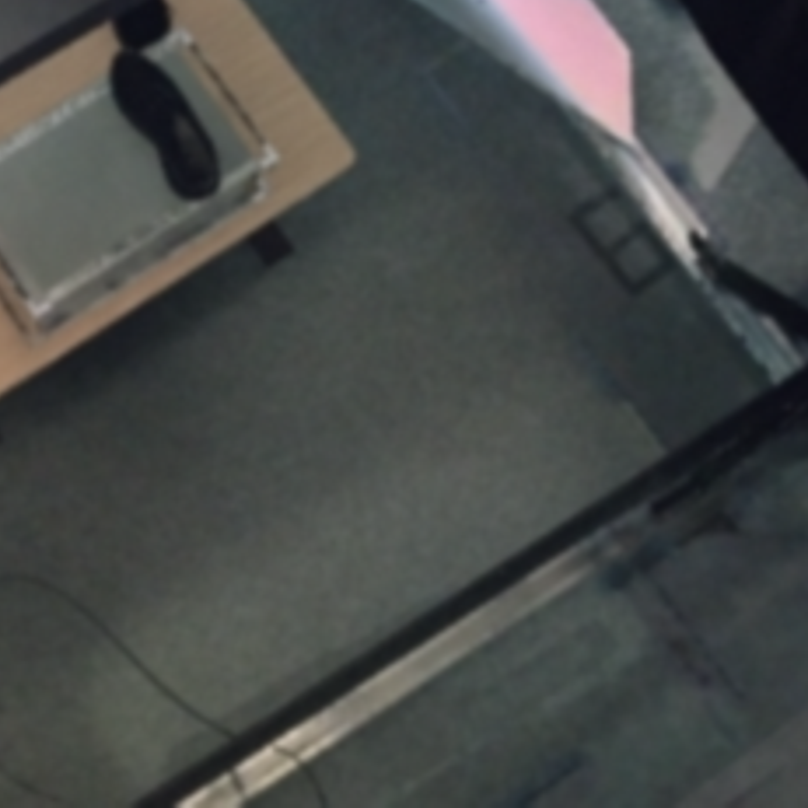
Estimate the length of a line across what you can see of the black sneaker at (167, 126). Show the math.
Real size ~ 27.4 cm
Edge pixels: (119, 52), (212, 195)
Apparent size = sqrt((212 - 119)**2 + (195 - 52)**2) = 171 px
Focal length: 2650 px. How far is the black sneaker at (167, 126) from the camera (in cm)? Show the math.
Depth = focal length * real size / apparent size = 2650 * 27.4 / 171 = 424.6 cm
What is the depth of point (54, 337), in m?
4.360
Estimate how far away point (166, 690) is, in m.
4.797
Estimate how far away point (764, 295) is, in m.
4.848
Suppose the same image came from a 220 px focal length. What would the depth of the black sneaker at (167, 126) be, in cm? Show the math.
Depth = focal length * real size / apparent size = 220 * 27.4 / 171 = 35.3 cm
